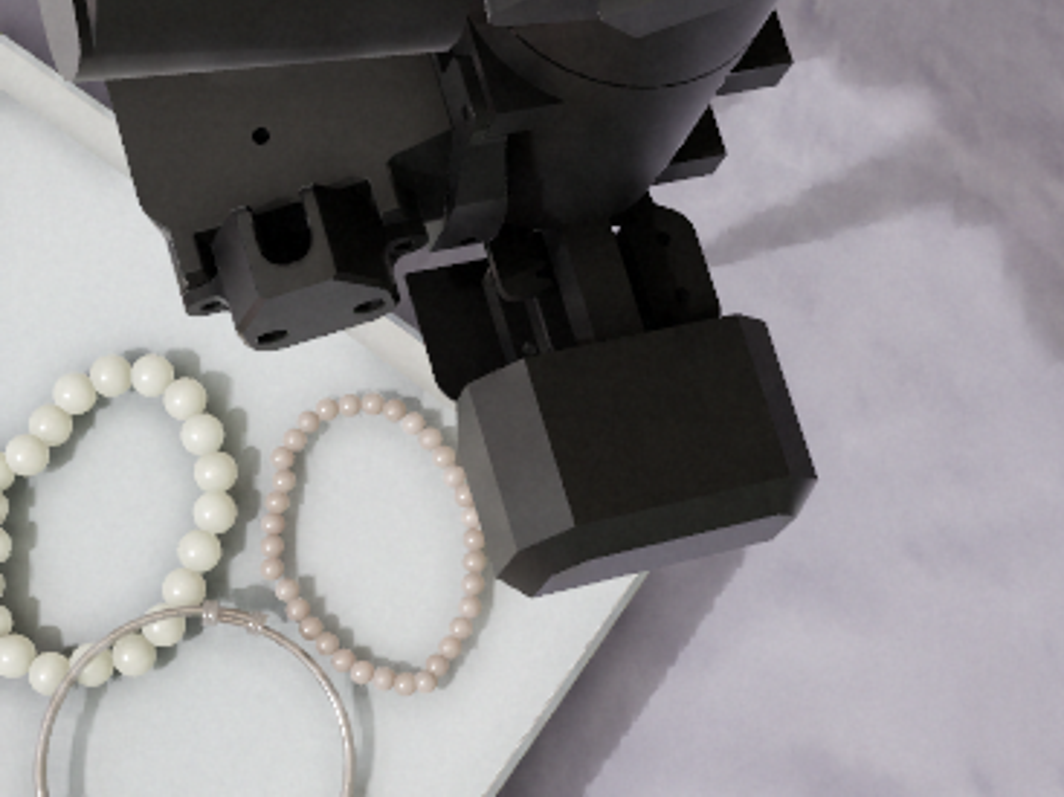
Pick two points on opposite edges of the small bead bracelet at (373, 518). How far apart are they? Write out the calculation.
Real size ≈ 7.0 cm
Edge pixels: (373, 391), (373, 683)
Size in the image = 683 − 391 = 292 px
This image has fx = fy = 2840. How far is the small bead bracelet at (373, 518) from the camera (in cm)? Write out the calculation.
Distance = focal length × real size / size in the image = 2840 × 7.0 / 292 = 68.1 cm
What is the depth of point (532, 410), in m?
0.522
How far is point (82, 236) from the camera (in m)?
0.691
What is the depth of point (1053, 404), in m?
0.714
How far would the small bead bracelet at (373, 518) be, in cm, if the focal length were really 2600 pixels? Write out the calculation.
Distance = focal length × real size / size in the image = 2600 × 7.0 / 292 = 62.3 cm
